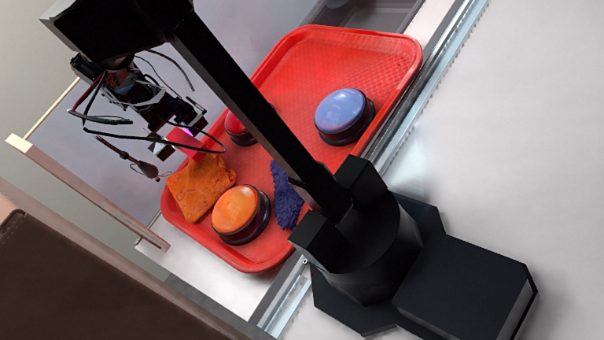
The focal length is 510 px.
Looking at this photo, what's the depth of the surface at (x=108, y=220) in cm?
159.4
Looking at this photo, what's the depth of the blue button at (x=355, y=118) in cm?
63.1
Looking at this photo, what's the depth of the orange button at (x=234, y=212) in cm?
63.1
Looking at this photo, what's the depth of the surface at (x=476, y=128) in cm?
58.3
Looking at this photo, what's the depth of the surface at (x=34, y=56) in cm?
134.1
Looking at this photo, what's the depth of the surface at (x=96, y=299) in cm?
41.1
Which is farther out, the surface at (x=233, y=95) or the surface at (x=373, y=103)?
surface at (x=373, y=103)
